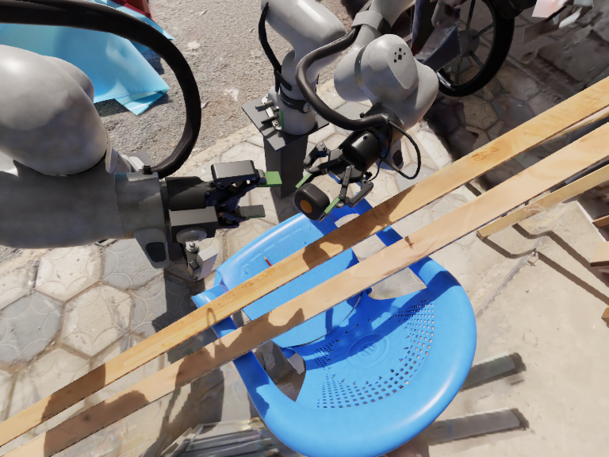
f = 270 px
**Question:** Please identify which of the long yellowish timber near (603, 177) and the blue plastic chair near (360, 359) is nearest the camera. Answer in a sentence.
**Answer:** When the long yellowish timber near (603, 177) and the blue plastic chair near (360, 359) are compared by distance to the camera, the closer is the blue plastic chair.

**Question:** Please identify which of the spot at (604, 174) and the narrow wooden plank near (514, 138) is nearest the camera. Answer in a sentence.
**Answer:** When the spot at (604, 174) and the narrow wooden plank near (514, 138) are compared by distance to the camera, the closer is the narrow wooden plank near (514, 138).

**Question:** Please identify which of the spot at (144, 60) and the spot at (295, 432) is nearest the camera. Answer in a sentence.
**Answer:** When the spot at (144, 60) and the spot at (295, 432) are compared by distance to the camera, the closer is the spot at (295, 432).

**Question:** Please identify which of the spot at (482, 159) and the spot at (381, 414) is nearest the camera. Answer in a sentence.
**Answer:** When the spot at (482, 159) and the spot at (381, 414) are compared by distance to the camera, the closer is the spot at (381, 414).

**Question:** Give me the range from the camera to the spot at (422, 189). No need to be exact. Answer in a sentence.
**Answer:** In this image, the depth of the spot at (422, 189) is roughly 60 centimetres.

